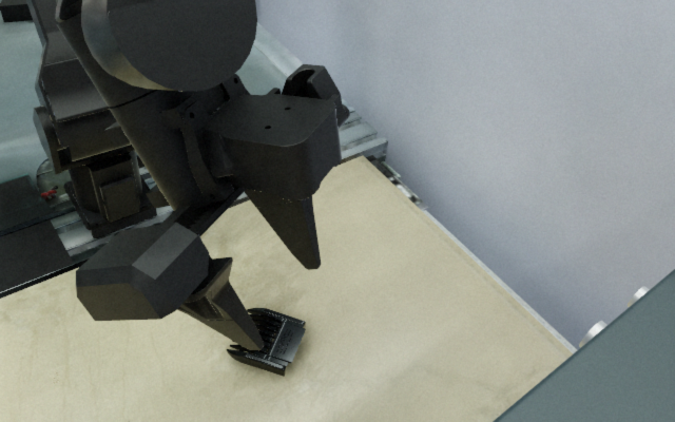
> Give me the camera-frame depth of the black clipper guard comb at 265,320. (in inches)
19.9
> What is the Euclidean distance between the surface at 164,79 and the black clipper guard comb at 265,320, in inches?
11.7
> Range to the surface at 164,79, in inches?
9.5
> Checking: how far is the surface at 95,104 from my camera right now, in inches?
18.5
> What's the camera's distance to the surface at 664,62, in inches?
16.3
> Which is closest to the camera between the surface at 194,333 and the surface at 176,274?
surface at 176,274
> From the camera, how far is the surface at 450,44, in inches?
22.4
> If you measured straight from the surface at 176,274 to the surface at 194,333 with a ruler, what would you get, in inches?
8.9
